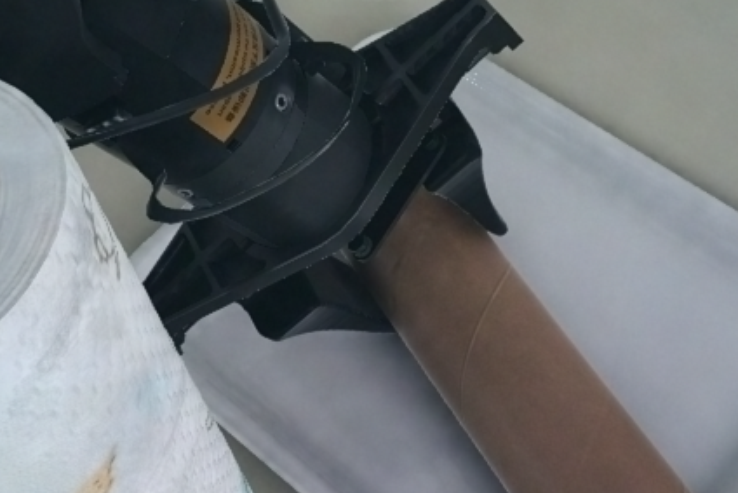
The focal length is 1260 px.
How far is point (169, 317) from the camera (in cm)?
42.4
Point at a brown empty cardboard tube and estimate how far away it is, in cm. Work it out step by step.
Position in the image: (570, 445)
Edge pixels: (477, 446), (587, 360)
Span in pixels = √((587 - 477)² + (446 - 360)²) = 140 px
True span ≈ 4.8 cm
Depth = focal length × true span / span in pixels = 1260 × 4.8 / 140 = 43.2 cm
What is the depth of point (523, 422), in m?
0.419
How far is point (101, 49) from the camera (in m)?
0.315
